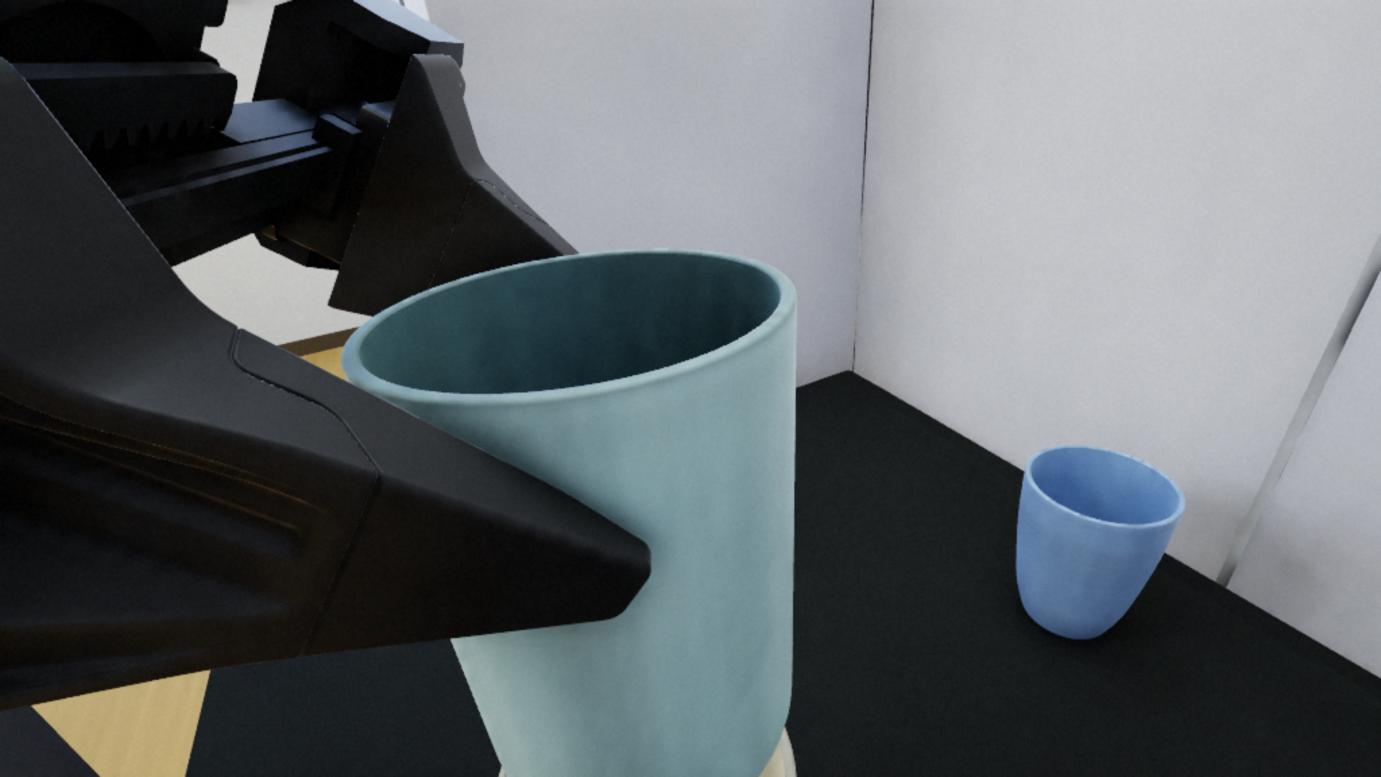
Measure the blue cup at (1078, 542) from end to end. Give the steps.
Real span ≈ 12.0 cm
Endpoints: (1040, 625), (1121, 452)
Apparent span = √((1121 − 1040)² + (625 − 452)²) = 191 px
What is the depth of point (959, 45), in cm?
49.4
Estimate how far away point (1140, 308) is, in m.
0.418
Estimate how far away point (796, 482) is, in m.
0.549
